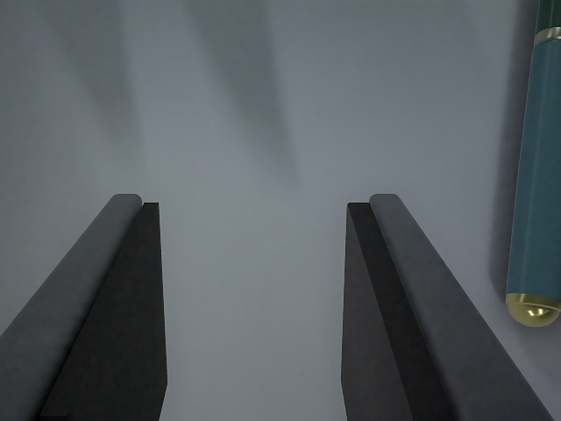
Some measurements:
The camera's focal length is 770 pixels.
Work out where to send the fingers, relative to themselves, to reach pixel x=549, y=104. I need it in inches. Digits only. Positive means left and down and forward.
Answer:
[-2.3, -0.6, 2.2]
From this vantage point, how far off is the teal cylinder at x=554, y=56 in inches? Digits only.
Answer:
6.3
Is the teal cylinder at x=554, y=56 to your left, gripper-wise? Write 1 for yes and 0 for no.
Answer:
0
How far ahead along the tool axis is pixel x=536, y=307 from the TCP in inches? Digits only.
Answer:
1.4
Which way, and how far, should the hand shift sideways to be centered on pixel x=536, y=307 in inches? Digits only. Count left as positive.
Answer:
-2.1
